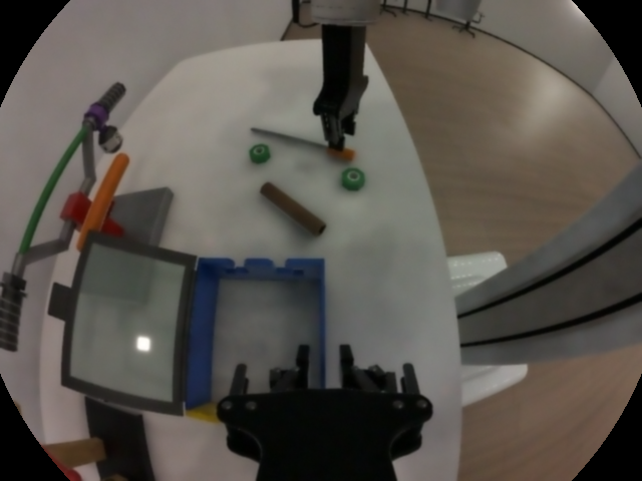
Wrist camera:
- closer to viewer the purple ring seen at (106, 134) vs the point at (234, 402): the point at (234, 402)
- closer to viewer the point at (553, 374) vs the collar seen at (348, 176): the collar seen at (348, 176)
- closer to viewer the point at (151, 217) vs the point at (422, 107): the point at (151, 217)
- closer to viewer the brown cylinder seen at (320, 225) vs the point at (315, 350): the point at (315, 350)
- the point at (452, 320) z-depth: 20.5 centimetres
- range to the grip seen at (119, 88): 17.7 centimetres
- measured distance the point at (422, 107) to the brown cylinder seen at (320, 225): 188.0 centimetres
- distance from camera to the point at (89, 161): 16.6 centimetres
